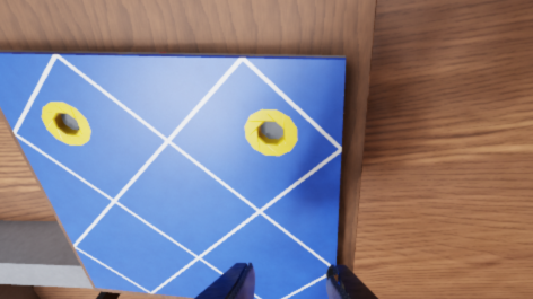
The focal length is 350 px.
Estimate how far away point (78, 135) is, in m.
0.128
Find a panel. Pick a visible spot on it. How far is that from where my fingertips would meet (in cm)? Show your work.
Where the fingertips would meet: at (289, 286), depth: about 10.8 cm
Panel: at (182, 185), depth: about 13.5 cm
Ahead = object depth - fingertip depth = 13.5 - 10.8 = 2.7 cm
Right of the fingertips: about -4.3 cm
Down from the fingertips: about -2.8 cm
Distance = sqrt(ahead^2 + right^2 + down^2) = sqrt(2.7^2 + (-4.3)^2 + (-2.8)^2) = 5.8 cm
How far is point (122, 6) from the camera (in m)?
0.109
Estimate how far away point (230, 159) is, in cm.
12.5
